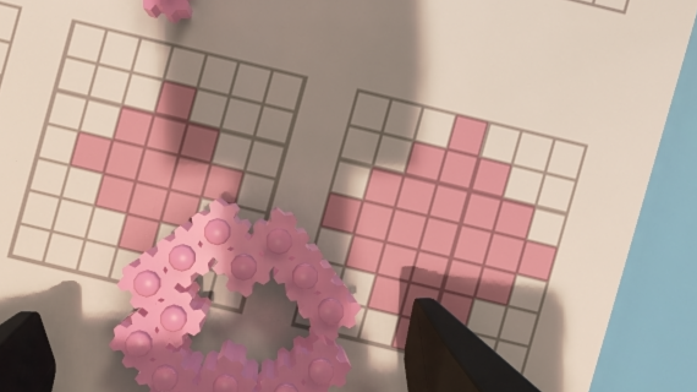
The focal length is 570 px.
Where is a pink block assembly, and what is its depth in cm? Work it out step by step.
Location: (169, 374)
Endpoints: (150, 387), (323, 259)
Apparent span = sqrt((323 - 150)**2 + (387 - 259)**2) = 215 px
True span ~ 3.6 cm
Depth = focal length * true span / apparent span = 570 * 3.6 / 215 = 9.5 cm
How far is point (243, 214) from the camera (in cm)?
10.7
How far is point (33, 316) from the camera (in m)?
0.090
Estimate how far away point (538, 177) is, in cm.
10.6
